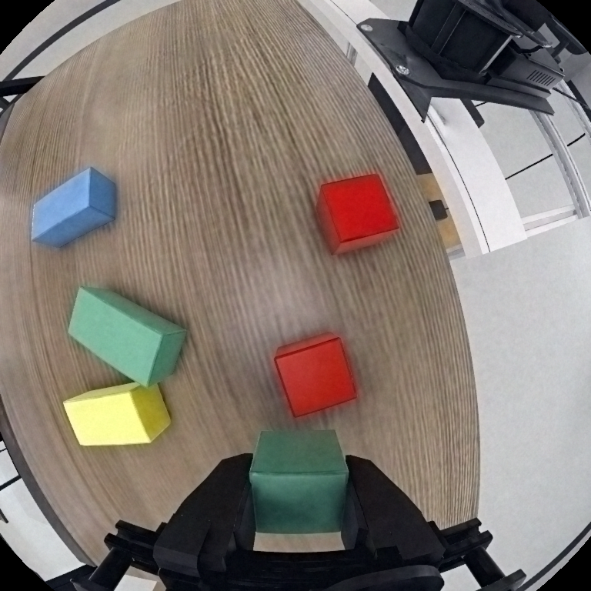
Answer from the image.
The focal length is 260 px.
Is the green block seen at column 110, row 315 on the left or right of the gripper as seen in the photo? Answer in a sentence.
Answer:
With respect to the fingers, the green block seen at column 110, row 315 is located on the left.
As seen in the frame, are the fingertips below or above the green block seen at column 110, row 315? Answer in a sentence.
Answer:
The fingertips appear below the green block seen at column 110, row 315 in the frame.
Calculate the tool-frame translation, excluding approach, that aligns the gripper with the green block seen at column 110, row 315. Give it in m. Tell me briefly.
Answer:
It's 0.091 metres left and 0.059 metres up.
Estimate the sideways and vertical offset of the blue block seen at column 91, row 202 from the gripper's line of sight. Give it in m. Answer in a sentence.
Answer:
The sideways and vertical offset from the gripper's axis to the blue block seen at column 91, row 202 is 0.117 metres left and 0.121 metres up.
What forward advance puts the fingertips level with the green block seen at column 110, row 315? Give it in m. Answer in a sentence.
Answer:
The green block seen at column 110, row 315 lies ahead of the gripper tips, along the gripper axis, by 0.024 metres.
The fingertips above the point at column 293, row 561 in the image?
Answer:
Yes.
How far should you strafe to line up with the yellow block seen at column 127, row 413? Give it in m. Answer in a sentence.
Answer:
With respect to the gripper tips, the lateral displacement of the yellow block seen at column 127, row 413 is 0.086 metres left.
